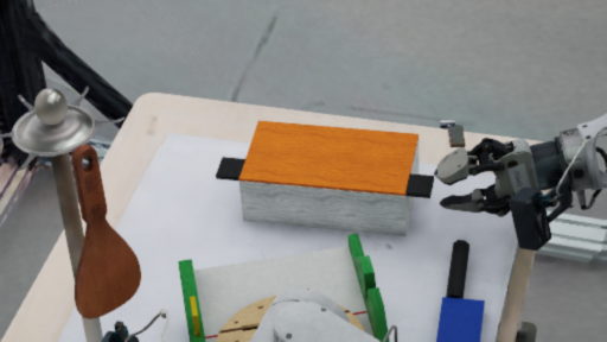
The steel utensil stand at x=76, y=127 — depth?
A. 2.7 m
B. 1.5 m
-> B
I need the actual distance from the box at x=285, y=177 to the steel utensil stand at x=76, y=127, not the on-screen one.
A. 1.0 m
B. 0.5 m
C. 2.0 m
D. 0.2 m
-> B
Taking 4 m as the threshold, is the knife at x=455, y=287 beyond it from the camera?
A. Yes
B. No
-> B
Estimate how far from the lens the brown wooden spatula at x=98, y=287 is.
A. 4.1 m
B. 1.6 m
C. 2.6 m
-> B
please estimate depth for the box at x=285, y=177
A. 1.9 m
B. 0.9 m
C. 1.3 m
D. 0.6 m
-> A
